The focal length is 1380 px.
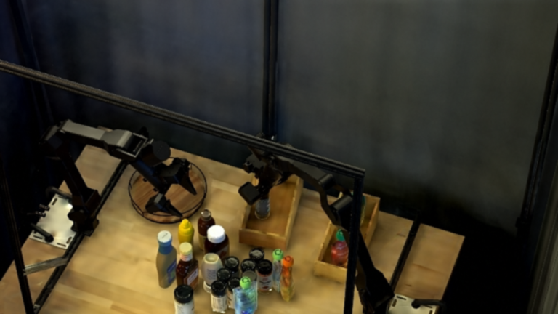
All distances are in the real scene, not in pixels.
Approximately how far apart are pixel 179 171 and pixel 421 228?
843 mm

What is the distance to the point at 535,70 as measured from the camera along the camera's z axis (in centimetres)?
388.1

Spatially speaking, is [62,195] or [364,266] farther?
[62,195]

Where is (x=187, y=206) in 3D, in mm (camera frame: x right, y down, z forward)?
(-278, 152, 4215)

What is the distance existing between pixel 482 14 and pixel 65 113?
1622 mm

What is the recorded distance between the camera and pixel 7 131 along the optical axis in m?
4.581

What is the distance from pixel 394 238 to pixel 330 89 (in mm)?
499

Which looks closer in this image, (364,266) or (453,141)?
(364,266)

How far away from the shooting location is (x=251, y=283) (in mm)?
3907

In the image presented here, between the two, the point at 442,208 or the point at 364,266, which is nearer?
the point at 364,266

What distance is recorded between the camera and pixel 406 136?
4.276 m

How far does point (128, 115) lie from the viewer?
466.2 centimetres

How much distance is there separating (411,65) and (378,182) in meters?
0.563

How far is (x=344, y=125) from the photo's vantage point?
171.35 inches

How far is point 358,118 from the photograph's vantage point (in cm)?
430.3

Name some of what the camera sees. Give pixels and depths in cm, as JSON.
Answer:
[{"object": "brown condiment bottle", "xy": [192, 264], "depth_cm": 393.2}, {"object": "orange capped baby food pouch", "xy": [287, 280], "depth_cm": 394.3}, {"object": "black capped spice jar", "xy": [220, 302], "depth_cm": 393.9}]

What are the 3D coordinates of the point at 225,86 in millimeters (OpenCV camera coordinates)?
(-170, -224, 4413)

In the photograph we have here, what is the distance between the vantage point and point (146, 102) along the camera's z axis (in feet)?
15.043
